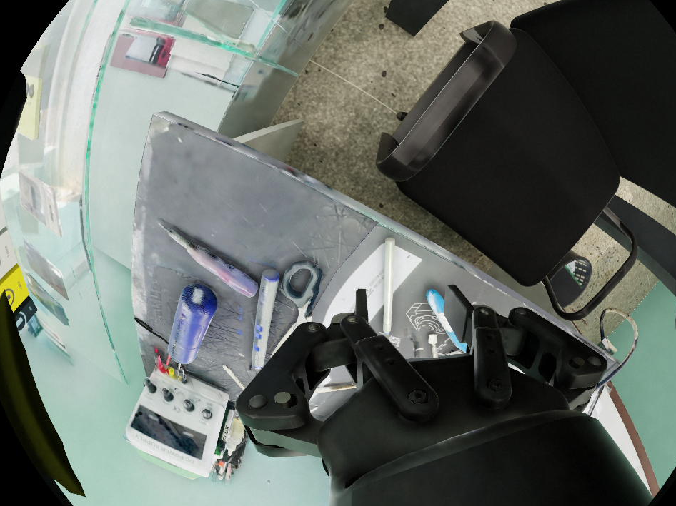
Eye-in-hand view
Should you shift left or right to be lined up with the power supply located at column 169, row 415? Confirmed: left.
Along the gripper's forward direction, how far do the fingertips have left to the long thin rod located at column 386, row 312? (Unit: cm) 7.0 cm or so.
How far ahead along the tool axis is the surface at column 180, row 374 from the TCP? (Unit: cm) Looks like 9.7 cm.
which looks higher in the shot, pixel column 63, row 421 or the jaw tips The jaw tips are higher in the shot.
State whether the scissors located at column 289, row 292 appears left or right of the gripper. Left!
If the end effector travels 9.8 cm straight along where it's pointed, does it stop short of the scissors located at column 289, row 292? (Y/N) N
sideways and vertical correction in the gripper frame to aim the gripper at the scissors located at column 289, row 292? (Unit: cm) The alignment correction needed for the scissors located at column 289, row 292 in the gripper's frame is 9.5 cm to the left and 2.7 cm down.
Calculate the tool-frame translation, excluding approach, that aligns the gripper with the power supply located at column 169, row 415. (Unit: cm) It's 31.2 cm to the left and 23.1 cm down in the gripper's frame.
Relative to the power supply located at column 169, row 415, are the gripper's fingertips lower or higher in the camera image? The gripper's fingertips are higher in the camera image.
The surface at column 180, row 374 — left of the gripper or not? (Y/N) Y
